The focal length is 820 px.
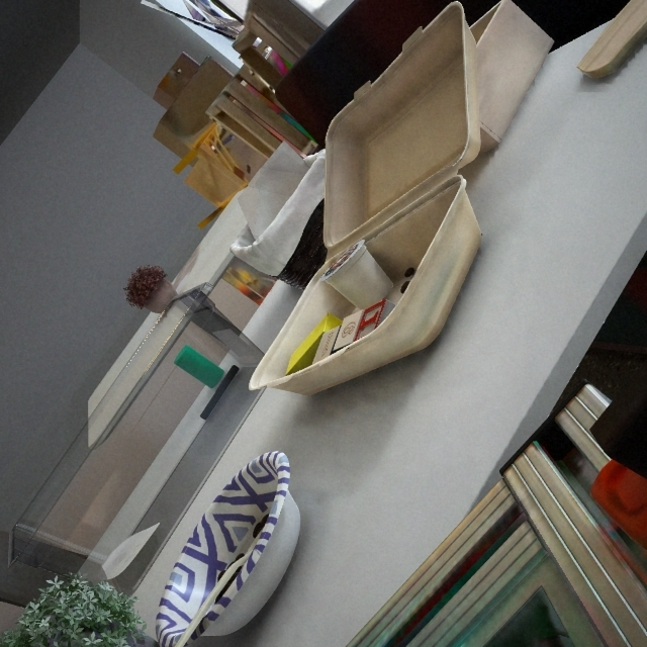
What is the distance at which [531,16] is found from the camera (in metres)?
1.58

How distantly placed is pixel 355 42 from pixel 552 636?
2135 millimetres

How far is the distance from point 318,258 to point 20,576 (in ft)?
4.97

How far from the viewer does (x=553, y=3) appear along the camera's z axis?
4.932 ft

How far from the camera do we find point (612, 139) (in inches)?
20.81

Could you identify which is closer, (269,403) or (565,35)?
(269,403)

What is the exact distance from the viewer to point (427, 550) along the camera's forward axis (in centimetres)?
41.4

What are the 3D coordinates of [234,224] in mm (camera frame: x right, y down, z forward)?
(-219, -242, 2015)

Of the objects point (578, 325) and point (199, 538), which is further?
point (199, 538)

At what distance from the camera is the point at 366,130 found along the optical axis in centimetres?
80.8

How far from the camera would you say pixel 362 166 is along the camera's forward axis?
0.81 meters

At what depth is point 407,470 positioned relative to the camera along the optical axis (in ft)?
1.59

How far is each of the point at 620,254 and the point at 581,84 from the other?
253 mm

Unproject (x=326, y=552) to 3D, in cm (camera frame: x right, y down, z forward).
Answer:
(0.2, 14.1, 50.7)

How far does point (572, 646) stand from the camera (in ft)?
0.69

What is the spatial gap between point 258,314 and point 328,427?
0.50m

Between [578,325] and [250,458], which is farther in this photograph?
[250,458]
